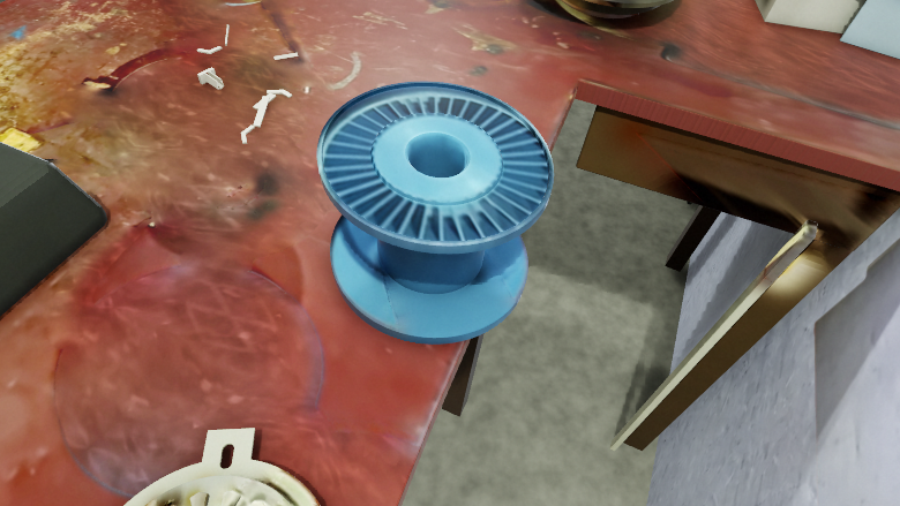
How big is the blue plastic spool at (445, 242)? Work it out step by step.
True size ≈ 16.3 cm
Opposite edges: (424, 80), (459, 341)
Apparent size = √((459 - 424)² + (341 - 80)²) = 263 px
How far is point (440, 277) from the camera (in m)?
0.338
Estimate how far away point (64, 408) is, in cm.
29.5
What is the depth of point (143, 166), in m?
0.404
